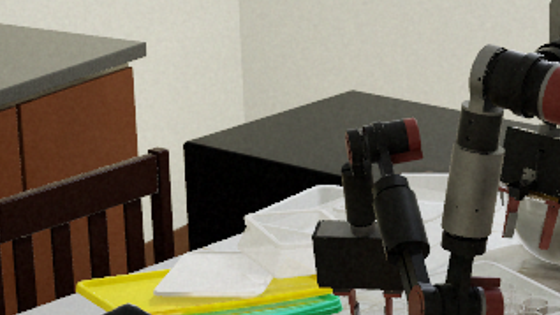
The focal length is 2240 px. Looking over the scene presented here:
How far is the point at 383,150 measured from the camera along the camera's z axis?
119.63 inches

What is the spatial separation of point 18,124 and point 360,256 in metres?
1.885

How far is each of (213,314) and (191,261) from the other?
0.737 feet

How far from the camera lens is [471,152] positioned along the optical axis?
282.7cm

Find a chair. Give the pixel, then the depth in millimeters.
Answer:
(108, 192), 3875 millimeters

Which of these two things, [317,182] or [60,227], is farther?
[317,182]

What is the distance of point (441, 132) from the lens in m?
4.663

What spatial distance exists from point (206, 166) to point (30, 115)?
0.479 m

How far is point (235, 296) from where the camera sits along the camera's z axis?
3.381 m

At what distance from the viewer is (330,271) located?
10.370 ft

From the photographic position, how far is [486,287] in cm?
291.7

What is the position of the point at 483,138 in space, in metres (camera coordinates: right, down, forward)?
(0.257, -0.025, 2.826)

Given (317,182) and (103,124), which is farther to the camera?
(103,124)

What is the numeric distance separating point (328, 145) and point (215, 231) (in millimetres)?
301

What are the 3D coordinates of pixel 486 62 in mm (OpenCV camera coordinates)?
(258, -119, 2794)

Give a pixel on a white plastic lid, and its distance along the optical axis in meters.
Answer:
(191,275), 3.450 meters

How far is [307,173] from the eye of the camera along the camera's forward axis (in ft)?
14.579

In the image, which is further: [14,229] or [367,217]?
[14,229]

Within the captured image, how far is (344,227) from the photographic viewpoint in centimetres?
314.7
